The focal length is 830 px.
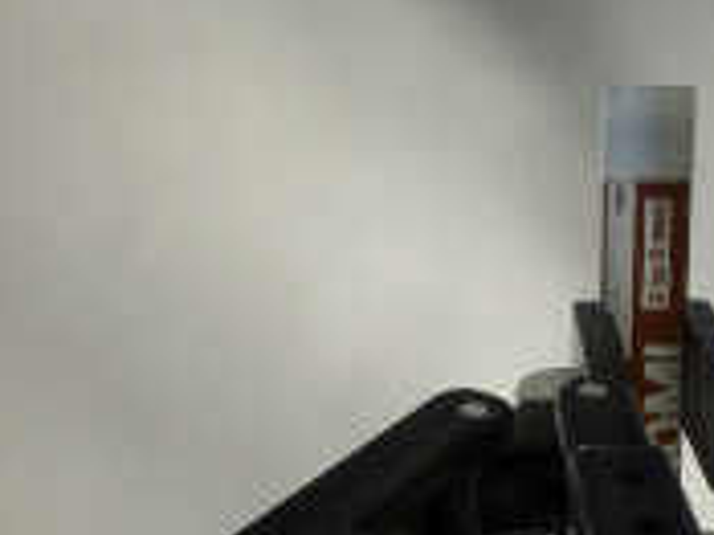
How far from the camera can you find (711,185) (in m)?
0.22

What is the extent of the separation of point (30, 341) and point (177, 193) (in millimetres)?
69

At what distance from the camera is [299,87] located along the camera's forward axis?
0.742 ft

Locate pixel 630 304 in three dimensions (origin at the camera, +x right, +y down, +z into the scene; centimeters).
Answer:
(5.3, 0.7, 15.1)

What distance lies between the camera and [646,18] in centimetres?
20.5

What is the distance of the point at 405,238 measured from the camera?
9.36 inches

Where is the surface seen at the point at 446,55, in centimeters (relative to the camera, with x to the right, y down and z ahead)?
(2.5, -5.6, 21.7)

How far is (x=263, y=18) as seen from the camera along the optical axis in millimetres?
221

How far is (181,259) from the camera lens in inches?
9.85

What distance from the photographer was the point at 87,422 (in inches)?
10.89

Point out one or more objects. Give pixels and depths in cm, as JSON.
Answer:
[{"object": "brown-and-white marker", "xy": [658, 238], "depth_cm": 14.7}]

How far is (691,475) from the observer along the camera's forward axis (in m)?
0.25
